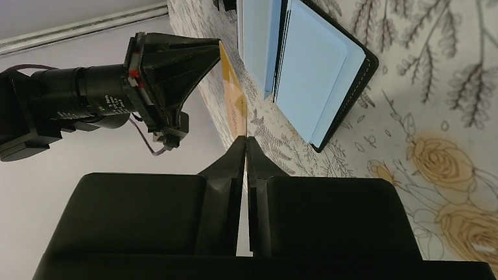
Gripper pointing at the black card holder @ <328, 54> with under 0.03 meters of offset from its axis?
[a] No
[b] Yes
a
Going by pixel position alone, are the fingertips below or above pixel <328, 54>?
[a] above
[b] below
b
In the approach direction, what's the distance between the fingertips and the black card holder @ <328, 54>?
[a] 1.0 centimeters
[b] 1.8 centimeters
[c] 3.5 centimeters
c
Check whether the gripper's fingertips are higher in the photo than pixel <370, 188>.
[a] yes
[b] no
a
